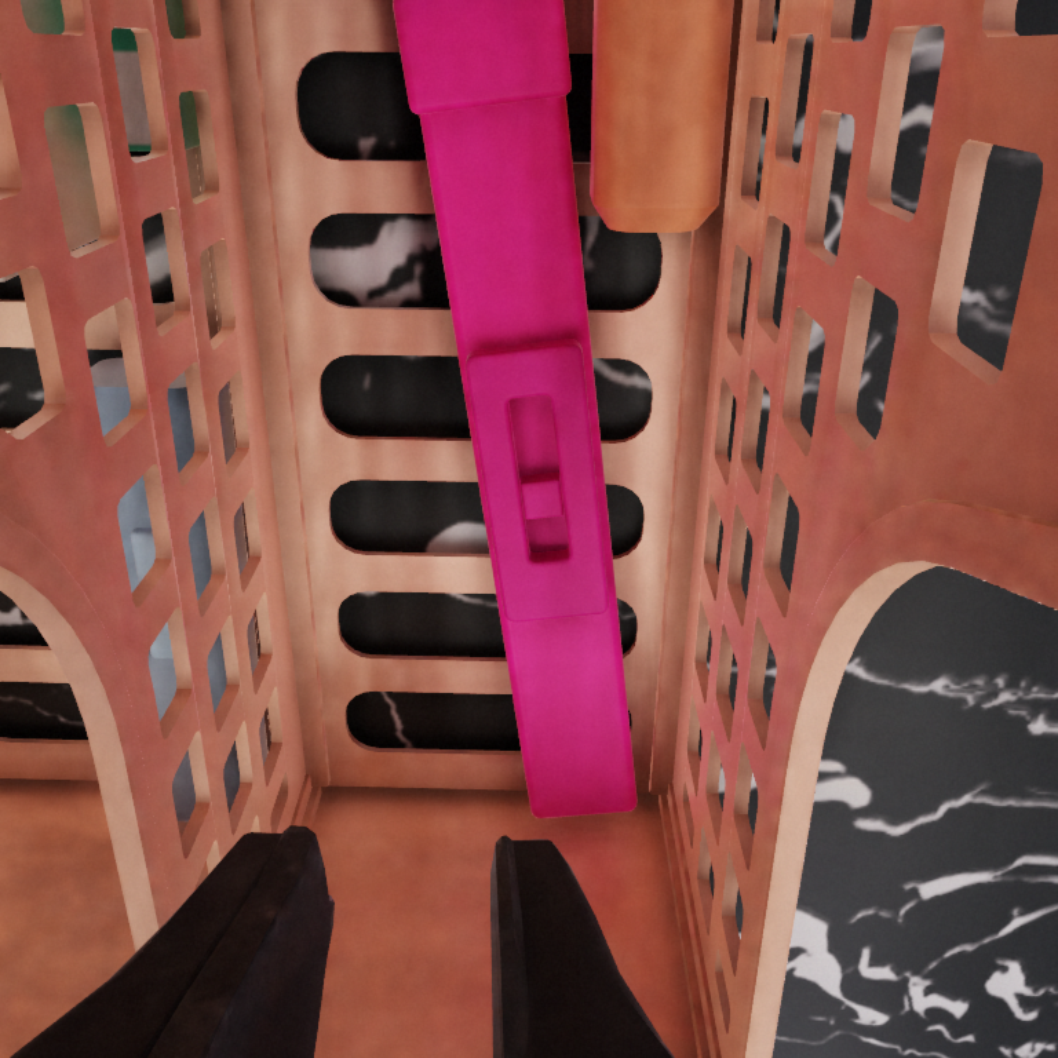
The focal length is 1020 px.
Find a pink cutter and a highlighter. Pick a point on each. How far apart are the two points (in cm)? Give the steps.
Pink cutter: at (493, 160), depth ≈ 15.4 cm
Highlighter: at (652, 58), depth ≈ 14.1 cm
Offset across the image ≈ 2.4 cm
Depth offset = 15.4 - 14.1 = 1.3 cm
Straight-line distance = √(offset across the image² + depth offset²) = √(2.4² + 1.3²) = 2.7 cm
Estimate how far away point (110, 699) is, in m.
0.113
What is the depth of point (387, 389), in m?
0.189
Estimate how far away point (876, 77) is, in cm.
9.1
